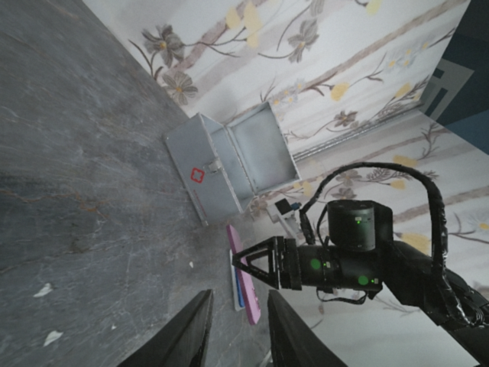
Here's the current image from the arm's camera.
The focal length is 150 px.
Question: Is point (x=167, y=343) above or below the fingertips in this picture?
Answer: below

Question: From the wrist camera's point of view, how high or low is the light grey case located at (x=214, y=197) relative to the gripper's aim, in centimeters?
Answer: 0.4 centimeters up

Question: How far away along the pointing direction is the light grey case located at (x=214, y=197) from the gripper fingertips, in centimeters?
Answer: 28.5 centimeters

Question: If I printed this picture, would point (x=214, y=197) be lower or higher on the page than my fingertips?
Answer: higher

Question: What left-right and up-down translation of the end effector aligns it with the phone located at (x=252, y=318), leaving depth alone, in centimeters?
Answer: 1.3 centimeters right, 13.2 centimeters down

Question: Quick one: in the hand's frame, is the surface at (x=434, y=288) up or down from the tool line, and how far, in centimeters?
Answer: 6.3 centimeters down

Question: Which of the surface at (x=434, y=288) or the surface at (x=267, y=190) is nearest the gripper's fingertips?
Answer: the surface at (x=434, y=288)

